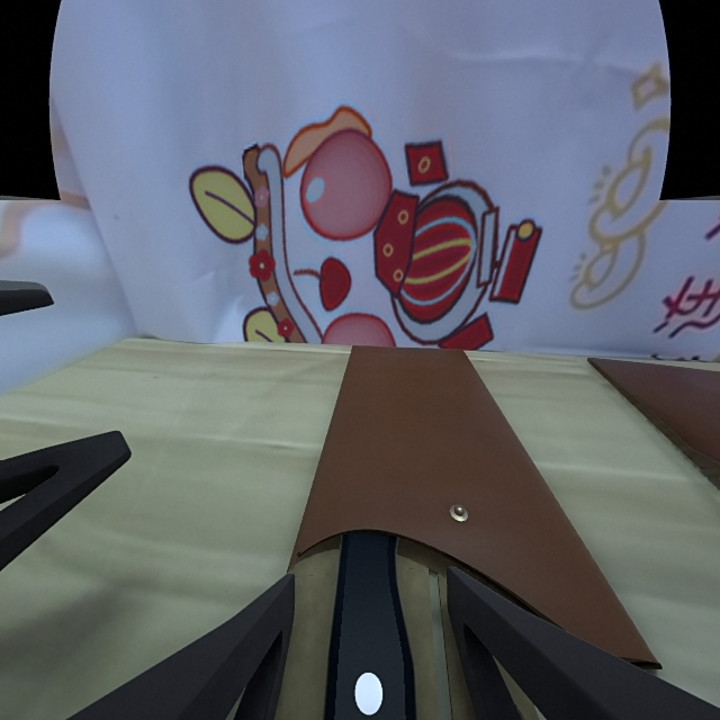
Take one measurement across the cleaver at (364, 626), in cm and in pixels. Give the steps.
Physical size ≈ 2.4 cm
Opposite edges: (330, 626), (406, 626)
Size in pixels = 406 − 330 = 76 px
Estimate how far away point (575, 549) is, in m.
0.11
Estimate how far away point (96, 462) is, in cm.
7.7
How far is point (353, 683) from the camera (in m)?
0.08
